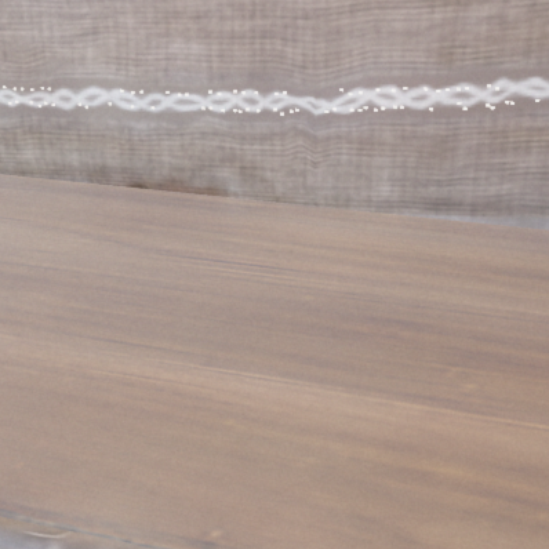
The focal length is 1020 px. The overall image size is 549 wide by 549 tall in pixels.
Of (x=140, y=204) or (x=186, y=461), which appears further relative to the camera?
(x=140, y=204)

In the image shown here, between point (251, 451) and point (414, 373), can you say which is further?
point (414, 373)

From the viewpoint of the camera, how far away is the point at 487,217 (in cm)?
46.4

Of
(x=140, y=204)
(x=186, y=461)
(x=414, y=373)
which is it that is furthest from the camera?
(x=140, y=204)

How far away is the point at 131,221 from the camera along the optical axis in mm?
459

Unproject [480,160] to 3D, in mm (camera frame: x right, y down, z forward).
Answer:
(91, -50, 454)

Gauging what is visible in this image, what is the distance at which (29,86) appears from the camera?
19.44 inches

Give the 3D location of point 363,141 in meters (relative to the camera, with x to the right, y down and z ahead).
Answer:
(0.040, -0.060, 0.463)

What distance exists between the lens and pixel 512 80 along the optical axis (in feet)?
1.435

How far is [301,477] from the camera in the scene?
0.273 metres

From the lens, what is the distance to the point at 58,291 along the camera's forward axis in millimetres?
385

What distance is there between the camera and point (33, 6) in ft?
1.559

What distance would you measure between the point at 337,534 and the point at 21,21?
12.80 inches

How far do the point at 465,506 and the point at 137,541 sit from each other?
8.3 centimetres

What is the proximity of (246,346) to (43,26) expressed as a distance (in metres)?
0.221

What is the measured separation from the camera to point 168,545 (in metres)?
0.245

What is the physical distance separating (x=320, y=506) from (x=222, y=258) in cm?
17.3

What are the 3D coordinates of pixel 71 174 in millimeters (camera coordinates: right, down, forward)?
(-103, -51, 511)

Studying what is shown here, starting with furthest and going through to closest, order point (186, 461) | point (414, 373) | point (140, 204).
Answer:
point (140, 204)
point (414, 373)
point (186, 461)

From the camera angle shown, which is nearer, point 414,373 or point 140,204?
point 414,373

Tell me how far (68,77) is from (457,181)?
191 mm

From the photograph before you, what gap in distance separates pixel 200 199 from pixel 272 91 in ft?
0.209

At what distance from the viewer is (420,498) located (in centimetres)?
26.5
